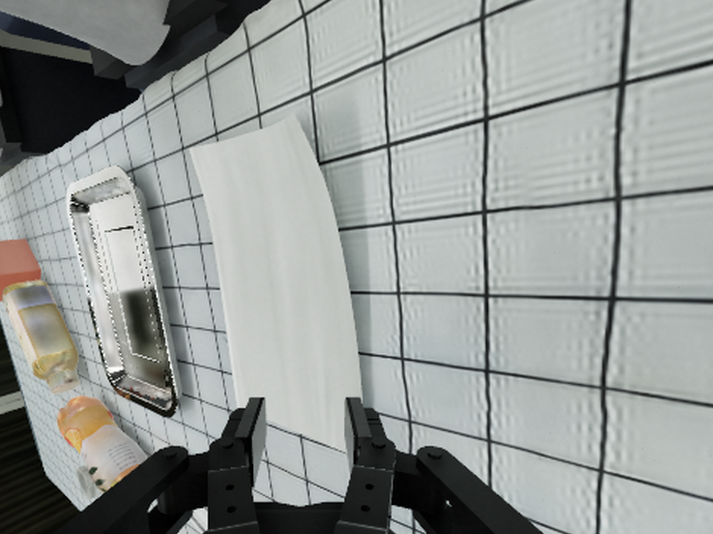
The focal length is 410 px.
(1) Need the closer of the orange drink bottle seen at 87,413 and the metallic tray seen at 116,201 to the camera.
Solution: the metallic tray
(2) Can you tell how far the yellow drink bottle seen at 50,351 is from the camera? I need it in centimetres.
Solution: It's 61.4 centimetres away.
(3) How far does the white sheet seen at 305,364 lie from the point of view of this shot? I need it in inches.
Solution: Estimated at 11.4 inches.
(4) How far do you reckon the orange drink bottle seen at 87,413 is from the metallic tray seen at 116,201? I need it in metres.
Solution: Approximately 0.310 metres.
